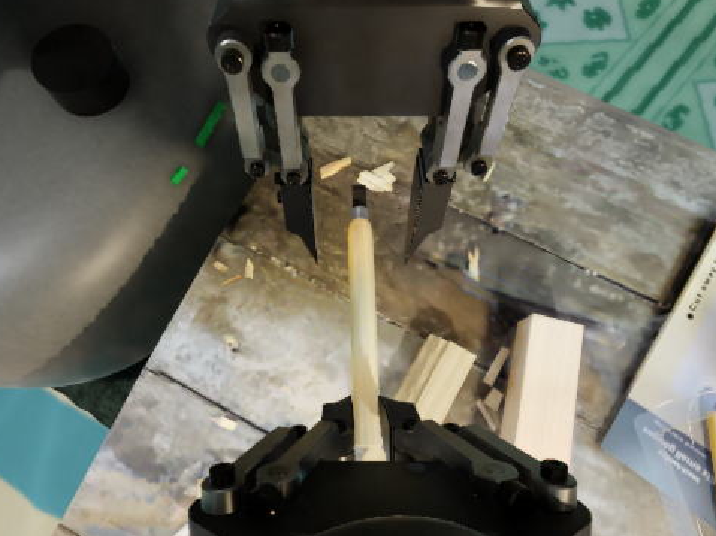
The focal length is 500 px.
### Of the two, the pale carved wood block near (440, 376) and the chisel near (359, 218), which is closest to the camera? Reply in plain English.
The chisel.

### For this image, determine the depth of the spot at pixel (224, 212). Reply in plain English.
The spot at pixel (224, 212) sits about 0.460 m away.

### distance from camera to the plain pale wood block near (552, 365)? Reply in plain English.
It's about 0.303 m away.

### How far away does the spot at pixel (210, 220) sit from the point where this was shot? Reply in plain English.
Close to 0.441 m.

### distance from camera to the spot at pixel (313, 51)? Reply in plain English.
Maybe 0.143 m.

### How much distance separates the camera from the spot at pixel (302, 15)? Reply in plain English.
Somewhere near 0.135 m.

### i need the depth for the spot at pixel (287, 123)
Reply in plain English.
The camera is 0.154 m from the spot at pixel (287, 123).

